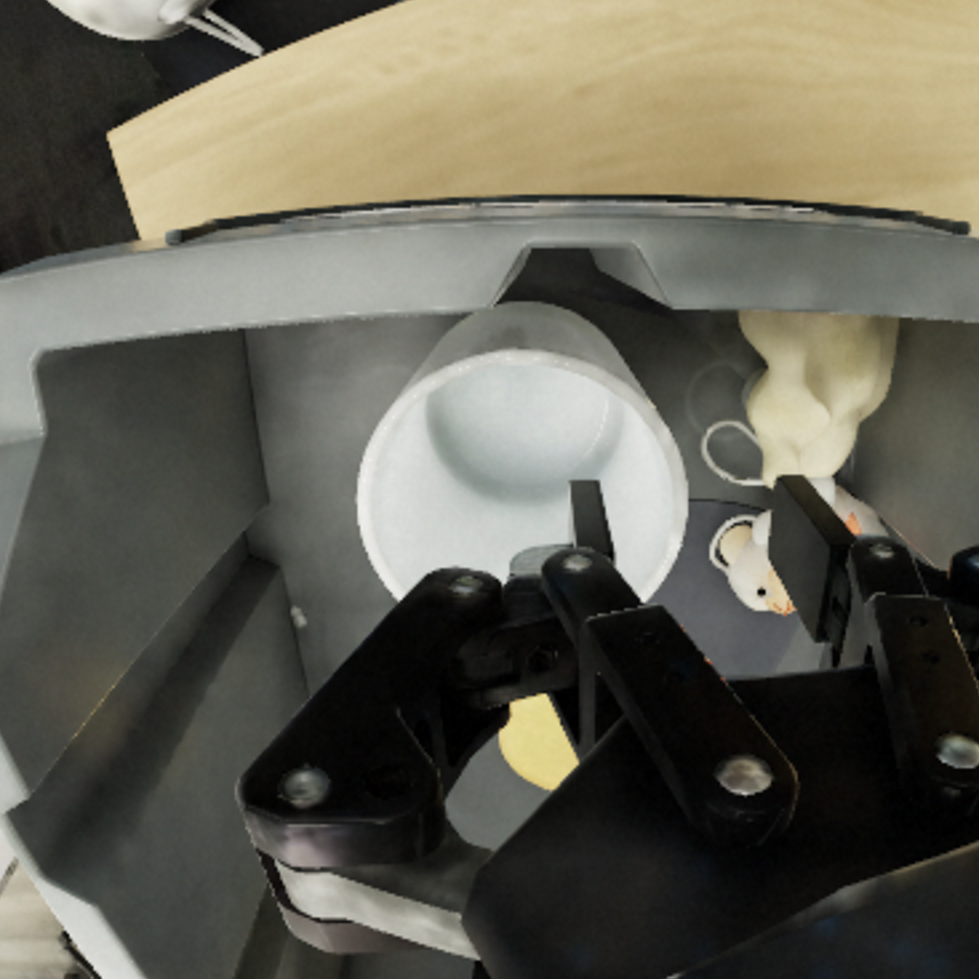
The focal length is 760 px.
Prompt: you're the gripper. is the cream plush toy @ (828, 393) less than 20 centimeters from your fingertips?
Response: yes

Prompt: Point (118, 161): nearer than 18 centimeters to the end effector's fingertips?
Response: no

